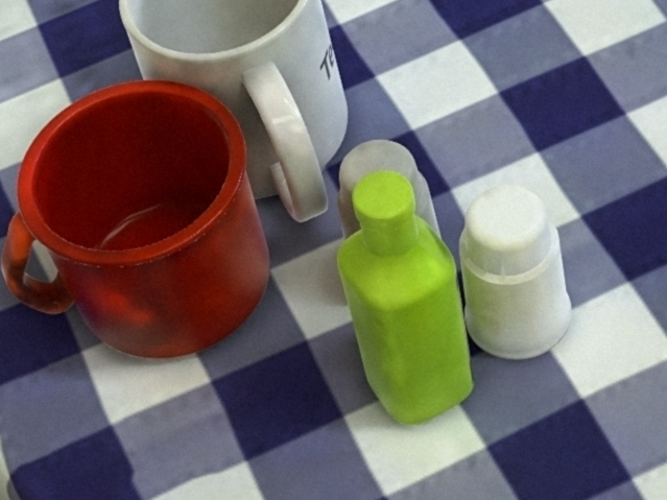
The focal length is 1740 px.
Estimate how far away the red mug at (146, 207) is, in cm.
72.1
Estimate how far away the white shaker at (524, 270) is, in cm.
67.9
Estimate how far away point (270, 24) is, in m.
0.798
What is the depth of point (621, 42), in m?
0.800
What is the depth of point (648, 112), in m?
0.773
